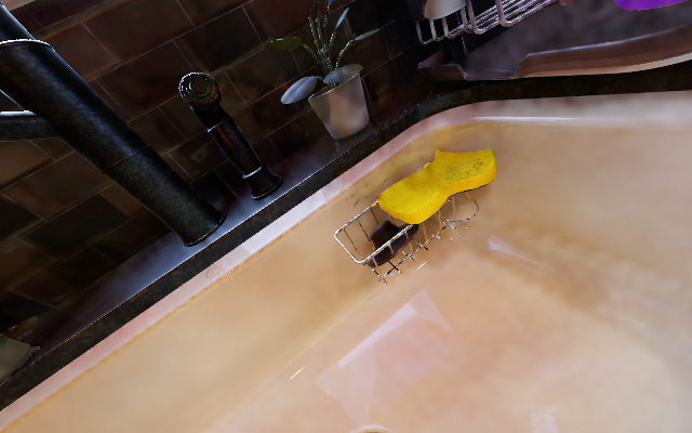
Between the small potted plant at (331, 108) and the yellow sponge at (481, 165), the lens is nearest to the yellow sponge.
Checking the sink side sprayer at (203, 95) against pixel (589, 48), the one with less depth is pixel (589, 48).
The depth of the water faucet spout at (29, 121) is 17.3 cm.
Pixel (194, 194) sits 25.6 cm from the camera.
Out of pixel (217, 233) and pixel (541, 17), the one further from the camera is pixel (541, 17).
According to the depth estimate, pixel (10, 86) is 16.4 cm from the camera.
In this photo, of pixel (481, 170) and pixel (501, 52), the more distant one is pixel (501, 52).
